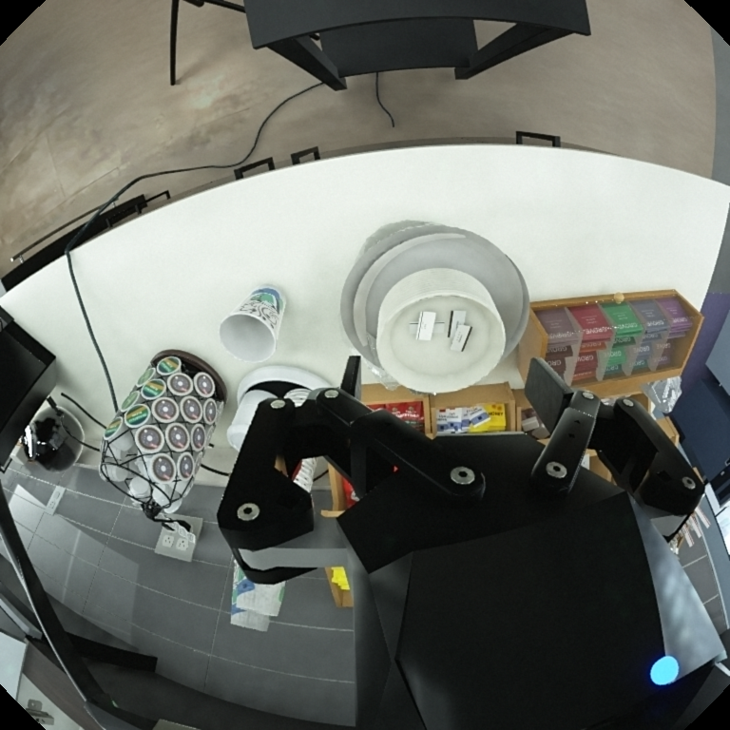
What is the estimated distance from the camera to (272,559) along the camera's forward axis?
0.231 feet

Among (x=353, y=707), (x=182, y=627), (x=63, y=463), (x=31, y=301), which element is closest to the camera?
(x=353, y=707)

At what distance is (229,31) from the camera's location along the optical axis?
72.3 centimetres

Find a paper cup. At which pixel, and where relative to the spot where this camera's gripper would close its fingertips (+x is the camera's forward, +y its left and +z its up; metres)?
[258,314], offset (0.244, 0.180, 0.065)

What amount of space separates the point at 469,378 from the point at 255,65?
131.5 cm

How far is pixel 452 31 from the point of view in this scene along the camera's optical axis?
22.64 inches

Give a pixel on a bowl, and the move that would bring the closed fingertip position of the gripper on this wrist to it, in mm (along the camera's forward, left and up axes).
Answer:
(413,363), offset (242, -20, 1)

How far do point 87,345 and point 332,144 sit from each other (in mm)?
1046

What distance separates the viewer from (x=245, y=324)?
49.1 cm

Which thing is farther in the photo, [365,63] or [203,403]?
[365,63]

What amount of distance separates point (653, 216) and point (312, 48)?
653 mm

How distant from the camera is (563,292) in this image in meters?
0.471

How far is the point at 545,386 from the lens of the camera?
0.137 metres

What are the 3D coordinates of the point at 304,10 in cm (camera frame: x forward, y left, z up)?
(25.4, 7.9, 46.2)

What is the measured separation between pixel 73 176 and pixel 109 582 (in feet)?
5.869

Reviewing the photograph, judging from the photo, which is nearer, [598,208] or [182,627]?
[598,208]

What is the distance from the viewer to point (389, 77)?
87.3 cm

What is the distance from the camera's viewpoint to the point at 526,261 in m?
0.446

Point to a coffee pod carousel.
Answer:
[186,383]

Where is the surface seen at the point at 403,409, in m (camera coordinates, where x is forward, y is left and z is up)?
(0.601, -0.070, -0.080)
